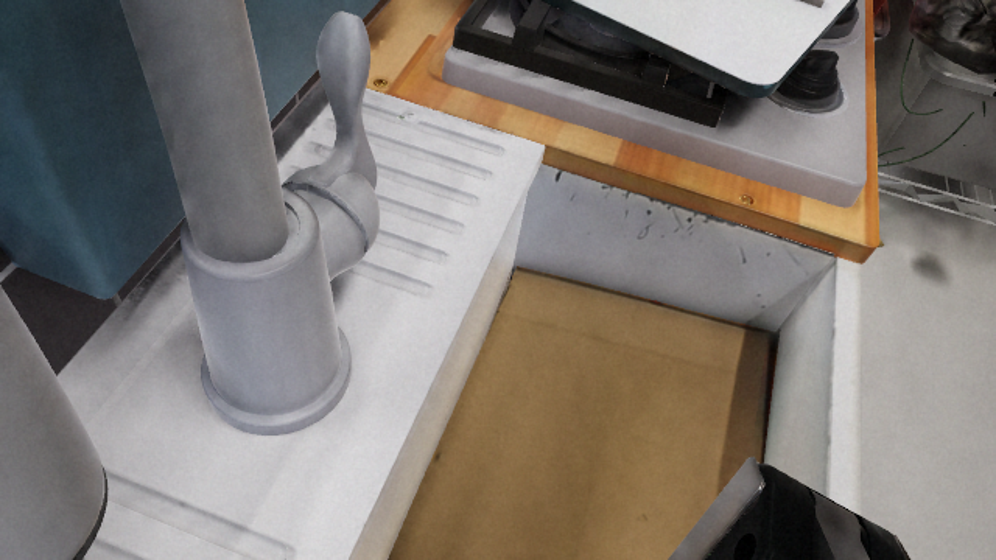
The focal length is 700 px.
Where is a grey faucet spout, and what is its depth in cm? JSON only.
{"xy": [199, 53], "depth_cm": 13.3}
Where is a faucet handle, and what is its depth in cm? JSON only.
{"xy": [352, 179], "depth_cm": 22.2}
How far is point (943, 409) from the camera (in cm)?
97.4
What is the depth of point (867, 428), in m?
0.940
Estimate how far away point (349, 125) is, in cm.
21.8
